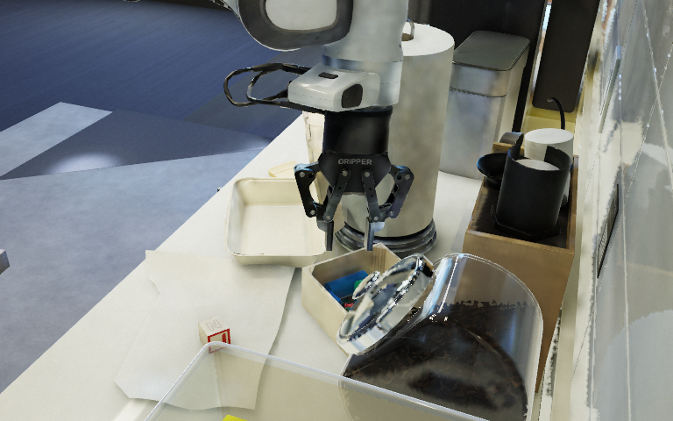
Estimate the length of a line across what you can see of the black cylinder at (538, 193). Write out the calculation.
Physical size ≈ 6.5 cm
Endpoints: (500, 187), (562, 197)
Size in pixels = sqrt((562 - 500)^2 + (197 - 187)^2) = 63 px
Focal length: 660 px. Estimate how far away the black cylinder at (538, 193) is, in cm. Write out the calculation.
Depth = focal length * physical size / size in pixels = 660 * 6.5 / 63 = 68.1 cm
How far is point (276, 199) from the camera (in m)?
1.15
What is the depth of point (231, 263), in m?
0.98
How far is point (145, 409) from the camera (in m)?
0.75
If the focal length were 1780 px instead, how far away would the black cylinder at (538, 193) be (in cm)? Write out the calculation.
Depth = focal length * physical size / size in pixels = 1780 * 6.5 / 63 = 183.7 cm
